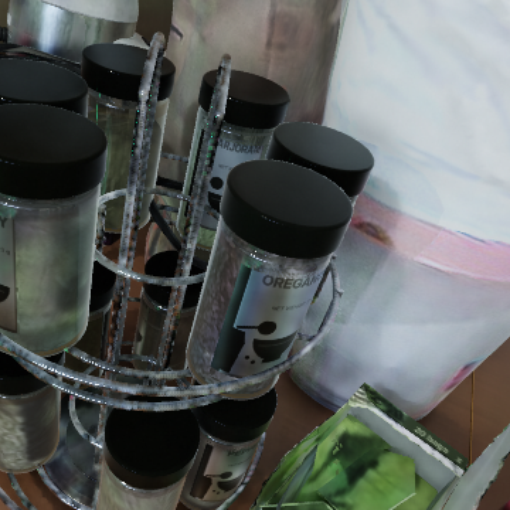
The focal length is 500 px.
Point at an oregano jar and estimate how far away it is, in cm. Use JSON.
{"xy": [264, 244], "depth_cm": 16.1}
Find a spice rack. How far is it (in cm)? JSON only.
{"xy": [84, 473], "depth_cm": 30.9}
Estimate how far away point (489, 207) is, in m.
0.253
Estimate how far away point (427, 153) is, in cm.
25.5
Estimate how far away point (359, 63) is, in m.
0.273
